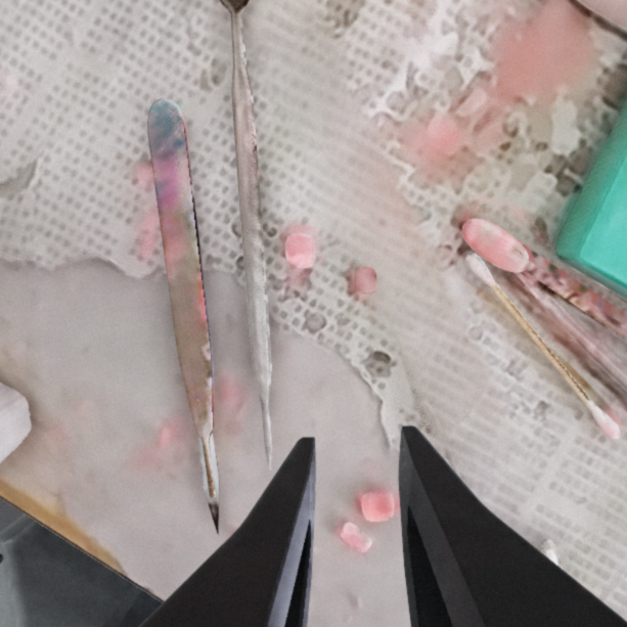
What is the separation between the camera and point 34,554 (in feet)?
2.334

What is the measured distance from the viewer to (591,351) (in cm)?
15.4

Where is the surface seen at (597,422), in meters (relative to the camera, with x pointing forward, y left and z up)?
(0.157, -0.092, -0.033)

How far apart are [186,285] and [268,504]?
99 millimetres

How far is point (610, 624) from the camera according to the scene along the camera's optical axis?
5.0cm

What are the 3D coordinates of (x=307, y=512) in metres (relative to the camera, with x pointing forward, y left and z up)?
(0.092, 0.000, -0.032)

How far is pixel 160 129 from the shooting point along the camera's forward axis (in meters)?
0.163

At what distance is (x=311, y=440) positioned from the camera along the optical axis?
107 mm

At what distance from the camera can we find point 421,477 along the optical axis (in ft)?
0.272

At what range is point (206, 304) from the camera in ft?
0.554

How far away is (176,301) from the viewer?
16.9 centimetres

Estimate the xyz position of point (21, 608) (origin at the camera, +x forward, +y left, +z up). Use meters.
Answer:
(0.669, 0.310, -0.315)

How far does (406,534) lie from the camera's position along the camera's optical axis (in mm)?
98
